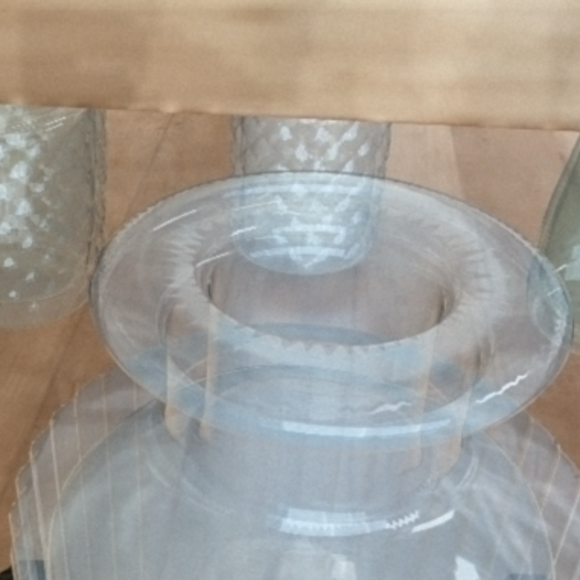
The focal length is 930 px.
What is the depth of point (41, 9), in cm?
7.0
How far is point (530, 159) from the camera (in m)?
0.427
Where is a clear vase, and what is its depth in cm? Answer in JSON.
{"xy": [288, 416], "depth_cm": 5.8}
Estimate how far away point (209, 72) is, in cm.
7.1
